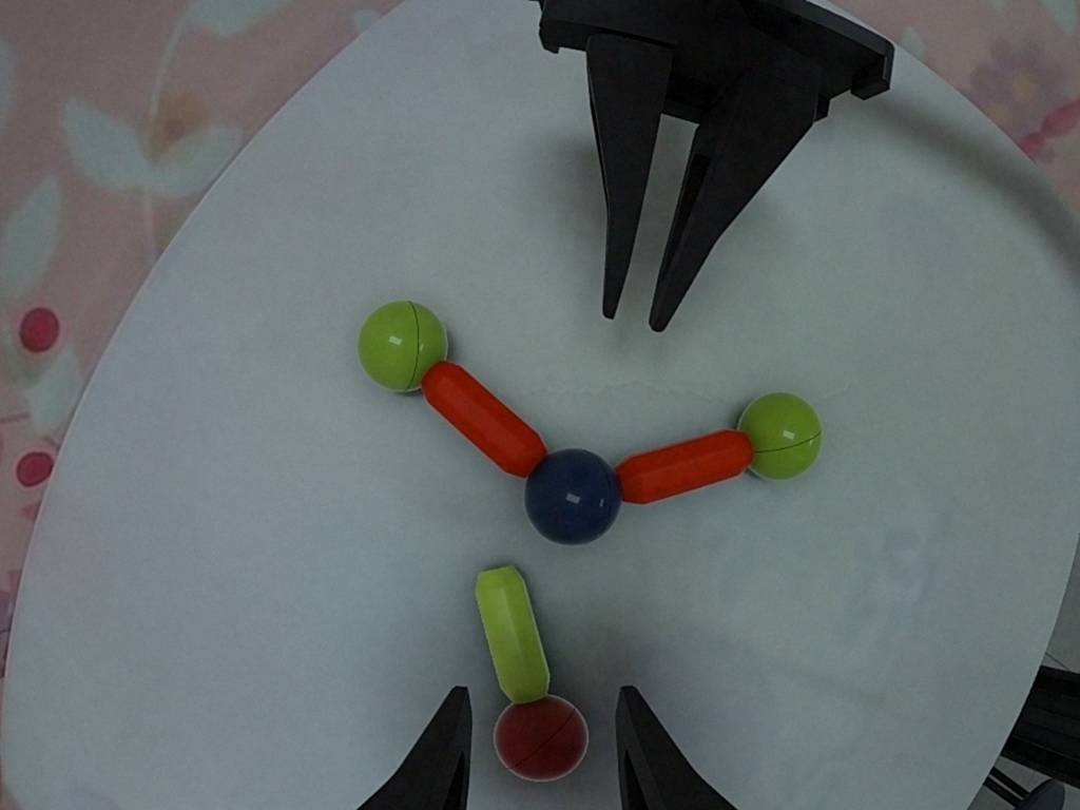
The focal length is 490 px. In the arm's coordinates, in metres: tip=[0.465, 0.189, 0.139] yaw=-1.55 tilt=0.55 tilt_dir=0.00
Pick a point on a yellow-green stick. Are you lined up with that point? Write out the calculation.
Yellow-green stick: at (524, 670)
Where the gripper would land: (539, 621)
Error right in the image ≈ -0.005 m
Error up in the image ≈ -0.013 m
Image right, in the arm's axes = (cos(yaw), sin(yaw)) = (cos(-1.55), sin(-1.55)) = (0.021, -1.000)
Image up, in the arm's axes = (-sin(yaw), cos(yaw)) = (1.000, 0.021)
Move = error right · image right + error up · image up = -0.005 · (0.021, -1.000) + (-0.013) · (1.000, 0.021) = (-0.013, 0.005) m
Target = tip + move = (0.465, 0.189) + (-0.013, 0.005) = (0.452, 0.194) m
Length of the move = √((-0.013)² + 0.005²) = 0.014 m
Lined up (within 0.02 m)? 0.014 < 0.02, so yes
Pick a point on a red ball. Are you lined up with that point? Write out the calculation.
Red ball: at (557, 725)
Where the gripper would land: (539, 621)
Error right in the image ≈ 0.005 m
Error up in the image ≈ -0.032 m
Image right, in the arm's axes = (cos(yaw), sin(yaw)) = (cos(-1.55), sin(-1.55)) = (0.021, -1.000)
Image up, in the arm's axes = (-sin(yaw), cos(yaw)) = (1.000, 0.021)
Move = error right · image right + error up · image up = 0.005 · (0.021, -1.000) + (-0.032) · (1.000, 0.021) = (-0.032, -0.006) m
Target = tip + move = (0.465, 0.189) + (-0.032, -0.006) = (0.433, 0.183) m
Length of the move = √((-0.032)² + (-0.006)²) = 0.033 m
Lined up (within 0.02 m)? 0.033 ≥ 0.02, so no
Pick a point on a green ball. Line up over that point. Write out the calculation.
Green ball: at (404, 345)
Where the gripper would land: (539, 621)
Error right in the image ≈ -0.047 m
Error up in the image ≈ 0.099 m
Image right, in the arm's axes = (cos(yaw), sin(yaw)) = (cos(-1.55), sin(-1.55)) = (0.021, -1.000)
Image up, in the arm's axes = (-sin(yaw), cos(yaw)) = (1.000, 0.021)
Move = error right · image right + error up · image up = -0.047 · (0.021, -1.000) + 0.099 · (1.000, 0.021) = (0.098, 0.049) m
Target = tip + move = (0.465, 0.189) + (0.098, 0.049) = (0.563, 0.238) m
Length of the move = √(0.098² + 0.049²) = 0.110 m
Lined up to begin with (within 0.02 m)? 0.110 ≥ 0.02, so no
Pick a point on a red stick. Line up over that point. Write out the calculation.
Red stick: at (515, 451)
Where the gripper would land: (539, 621)
Error right in the image ≈ -0.009 m
Error up in the image ≈ 0.064 m
Image right, in the arm's axes = (cos(yaw), sin(yaw)) = (cos(-1.55), sin(-1.55)) = (0.021, -1.000)
Image up, in the arm's axes = (-sin(yaw), cos(yaw)) = (1.000, 0.021)
Move = error right · image right + error up · image up = -0.009 · (0.021, -1.000) + 0.064 · (1.000, 0.021) = (0.064, 0.010) m
Target = tip + move = (0.465, 0.189) + (0.064, 0.010) = (0.529, 0.199) m
Length of the move = √(0.064² + 0.010²) = 0.065 m
Lined up to begin with (within 0.02 m)? 0.065 ≥ 0.02, so no
